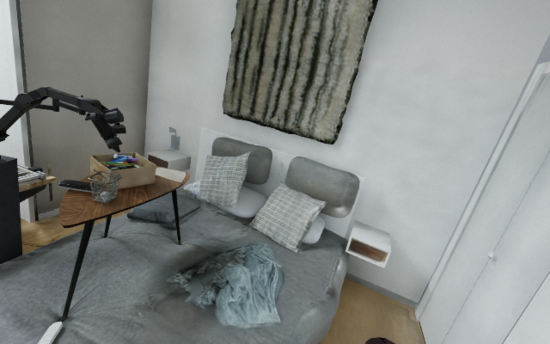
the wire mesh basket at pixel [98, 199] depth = 110 centimetres
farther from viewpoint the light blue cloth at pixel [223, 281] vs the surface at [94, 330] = the light blue cloth at pixel [223, 281]
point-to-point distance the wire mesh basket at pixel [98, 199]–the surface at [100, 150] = 184 centimetres
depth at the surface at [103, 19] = 225 centimetres
